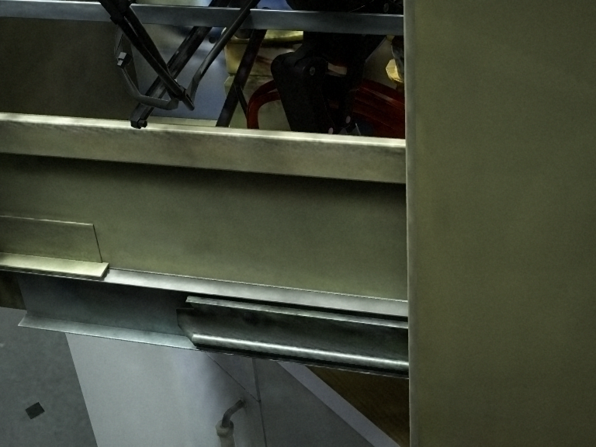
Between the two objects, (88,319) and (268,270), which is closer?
(268,270)

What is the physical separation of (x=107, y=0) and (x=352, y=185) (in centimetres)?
22.2

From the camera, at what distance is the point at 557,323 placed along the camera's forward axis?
59.2 cm

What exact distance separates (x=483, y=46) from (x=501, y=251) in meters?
0.127

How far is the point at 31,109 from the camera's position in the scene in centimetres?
79.6

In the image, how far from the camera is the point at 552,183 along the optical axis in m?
0.538

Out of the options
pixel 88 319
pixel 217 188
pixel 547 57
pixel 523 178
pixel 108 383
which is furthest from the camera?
pixel 108 383

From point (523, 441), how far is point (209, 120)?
456 mm

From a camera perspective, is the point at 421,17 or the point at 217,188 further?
the point at 217,188

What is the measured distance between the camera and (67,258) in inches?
27.89

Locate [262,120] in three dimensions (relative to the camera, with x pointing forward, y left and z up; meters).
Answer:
(0.881, 0.031, 0.091)

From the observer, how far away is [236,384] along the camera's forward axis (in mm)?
1097

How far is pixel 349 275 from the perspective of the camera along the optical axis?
0.652 metres

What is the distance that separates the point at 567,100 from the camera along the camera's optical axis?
0.507 meters

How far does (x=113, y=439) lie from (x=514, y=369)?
46.75 inches

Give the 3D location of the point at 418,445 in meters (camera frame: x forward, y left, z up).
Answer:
(0.685, -0.082, -0.151)

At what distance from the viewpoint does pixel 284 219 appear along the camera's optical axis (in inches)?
25.13
